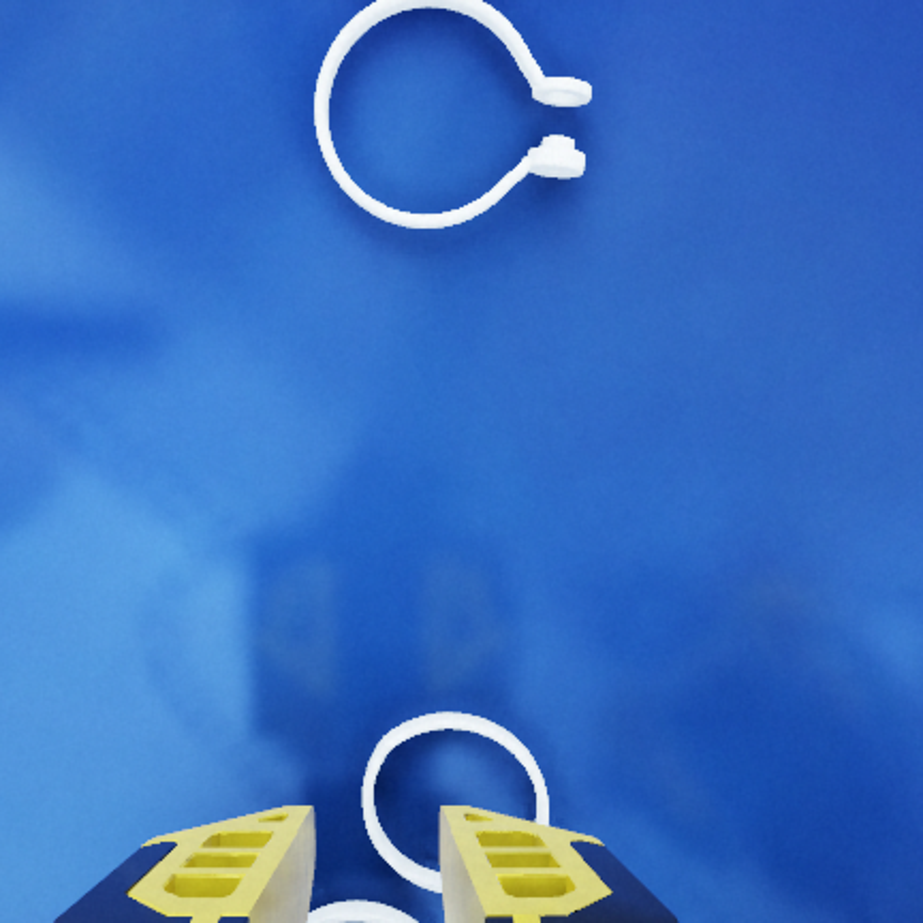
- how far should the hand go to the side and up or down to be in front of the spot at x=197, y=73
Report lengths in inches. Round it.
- Left 1 in; up 6 in.
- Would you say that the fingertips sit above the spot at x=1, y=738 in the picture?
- No.
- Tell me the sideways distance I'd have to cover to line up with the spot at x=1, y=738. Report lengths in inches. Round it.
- Left 4 in.
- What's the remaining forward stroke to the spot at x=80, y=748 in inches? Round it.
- 1 in.
